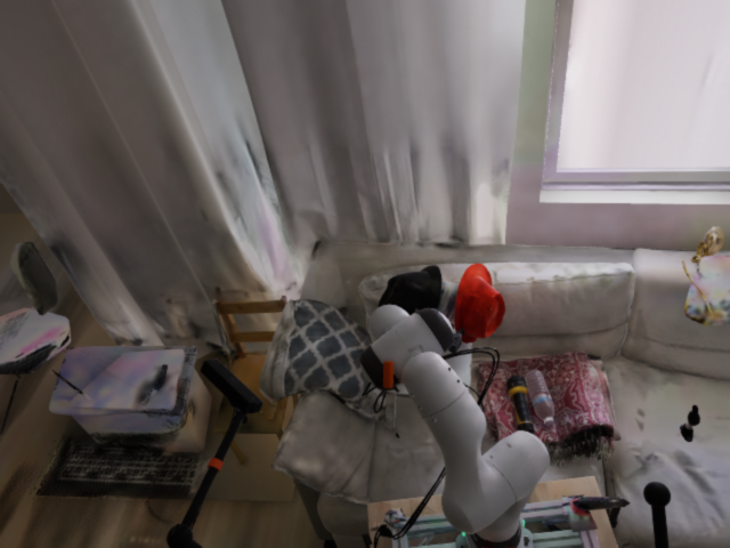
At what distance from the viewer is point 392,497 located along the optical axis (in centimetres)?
202.0

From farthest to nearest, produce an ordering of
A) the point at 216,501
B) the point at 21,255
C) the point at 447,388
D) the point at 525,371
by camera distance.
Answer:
the point at 216,501
the point at 21,255
the point at 525,371
the point at 447,388

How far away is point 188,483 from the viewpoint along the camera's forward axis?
105.50 inches

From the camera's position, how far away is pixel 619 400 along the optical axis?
2167 millimetres

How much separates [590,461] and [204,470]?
1589 millimetres

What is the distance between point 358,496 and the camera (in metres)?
2.021

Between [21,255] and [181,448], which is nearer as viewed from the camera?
[21,255]

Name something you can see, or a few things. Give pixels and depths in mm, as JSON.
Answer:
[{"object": "red patterned cloth", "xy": [581, 413], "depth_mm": 1980}, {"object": "clear plastic bottle", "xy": [548, 405], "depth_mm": 2047}, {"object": "colorful patterned fabric", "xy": [711, 271], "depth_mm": 1976}, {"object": "red hat", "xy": [485, 308], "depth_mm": 1934}]

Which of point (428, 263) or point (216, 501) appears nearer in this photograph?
point (428, 263)

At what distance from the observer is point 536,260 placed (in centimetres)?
226.8

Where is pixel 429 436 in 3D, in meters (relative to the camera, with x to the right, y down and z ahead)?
(0.223, 0.563, 2.181)

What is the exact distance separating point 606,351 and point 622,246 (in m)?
0.392

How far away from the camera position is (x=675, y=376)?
86.86 inches

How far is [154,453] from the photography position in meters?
2.802

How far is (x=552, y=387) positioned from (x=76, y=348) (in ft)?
6.649

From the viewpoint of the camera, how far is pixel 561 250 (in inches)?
90.30

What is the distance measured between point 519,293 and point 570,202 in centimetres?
38.0

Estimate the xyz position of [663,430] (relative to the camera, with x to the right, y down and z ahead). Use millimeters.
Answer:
(984, 518, 2078)
